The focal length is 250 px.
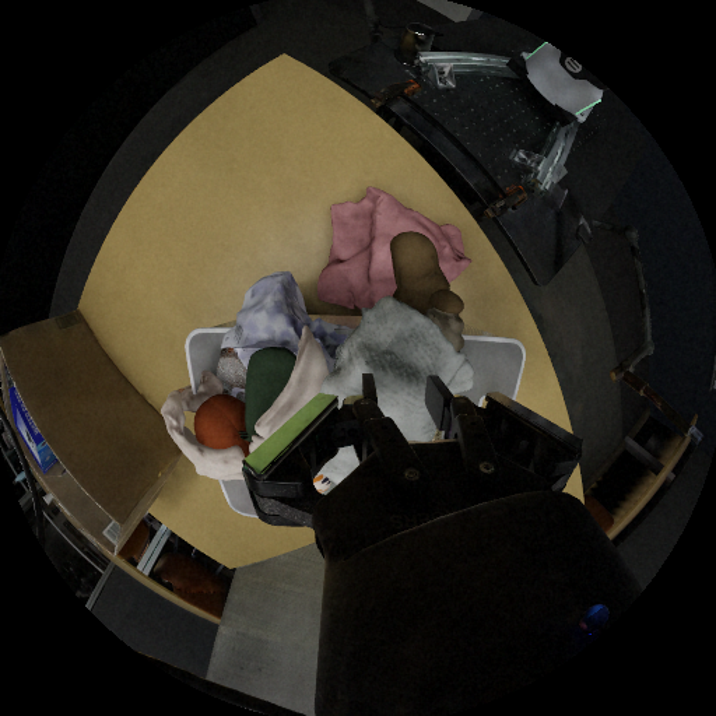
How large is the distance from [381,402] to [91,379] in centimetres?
58.1

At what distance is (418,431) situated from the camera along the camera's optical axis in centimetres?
20.7

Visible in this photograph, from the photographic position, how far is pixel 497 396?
118mm

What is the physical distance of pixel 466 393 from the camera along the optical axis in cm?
38.2

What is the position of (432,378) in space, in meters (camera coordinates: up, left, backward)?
(-0.013, -0.048, -0.158)

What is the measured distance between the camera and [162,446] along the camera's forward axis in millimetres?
389

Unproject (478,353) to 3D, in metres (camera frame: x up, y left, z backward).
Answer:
(0.007, -0.179, -0.347)

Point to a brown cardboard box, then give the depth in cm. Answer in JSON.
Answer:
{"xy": [105, 430], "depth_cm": 29.3}

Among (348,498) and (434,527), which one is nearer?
(434,527)

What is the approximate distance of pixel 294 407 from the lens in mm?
198

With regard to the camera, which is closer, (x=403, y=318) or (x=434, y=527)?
(x=434, y=527)

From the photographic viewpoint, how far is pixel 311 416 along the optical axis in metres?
0.102

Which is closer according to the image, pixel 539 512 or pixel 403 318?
pixel 539 512

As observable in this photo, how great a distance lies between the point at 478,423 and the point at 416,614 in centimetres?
8.6

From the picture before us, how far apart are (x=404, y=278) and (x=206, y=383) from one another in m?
0.244

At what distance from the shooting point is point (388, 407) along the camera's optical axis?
0.192m

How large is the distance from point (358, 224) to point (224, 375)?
0.275 m

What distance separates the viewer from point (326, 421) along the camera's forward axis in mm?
110

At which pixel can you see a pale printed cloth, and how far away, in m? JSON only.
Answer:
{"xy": [206, 460], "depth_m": 0.200}
